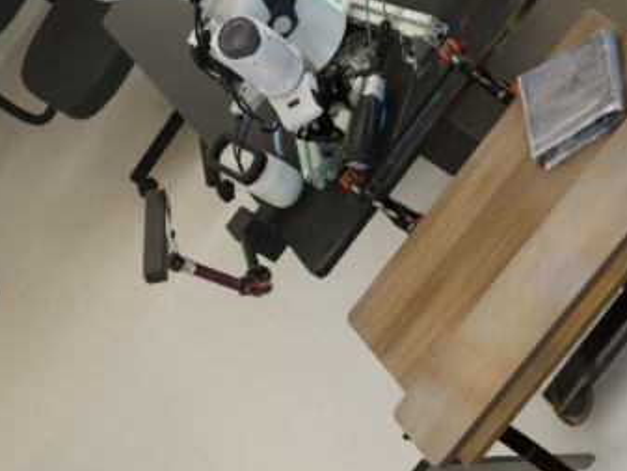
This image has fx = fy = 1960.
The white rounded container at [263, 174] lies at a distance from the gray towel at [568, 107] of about 0.6 m.
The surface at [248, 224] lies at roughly 3.3 m from the camera.
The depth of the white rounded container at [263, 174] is 3.3 m.
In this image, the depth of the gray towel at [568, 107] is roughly 3.0 m.
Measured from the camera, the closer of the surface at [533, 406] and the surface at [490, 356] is the surface at [490, 356].
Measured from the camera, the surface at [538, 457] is 3.2 m away.
